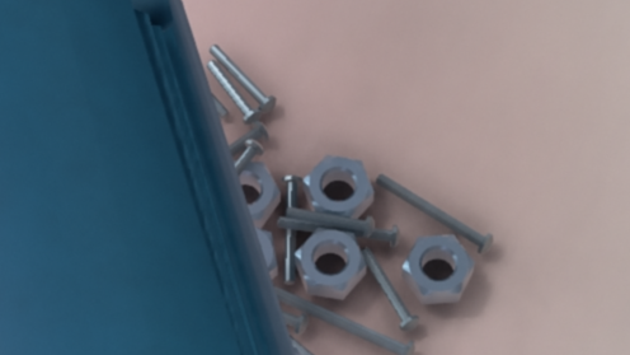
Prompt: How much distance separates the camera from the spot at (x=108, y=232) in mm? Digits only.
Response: 396

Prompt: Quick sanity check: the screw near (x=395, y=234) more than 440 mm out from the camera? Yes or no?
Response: Yes.

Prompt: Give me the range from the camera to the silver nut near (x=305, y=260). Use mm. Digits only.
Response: 915

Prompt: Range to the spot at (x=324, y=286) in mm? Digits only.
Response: 913

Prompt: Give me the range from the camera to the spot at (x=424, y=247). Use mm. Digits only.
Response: 916

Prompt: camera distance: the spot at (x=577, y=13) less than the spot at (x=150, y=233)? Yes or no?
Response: No.

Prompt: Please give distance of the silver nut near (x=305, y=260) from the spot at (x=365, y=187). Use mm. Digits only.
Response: 28

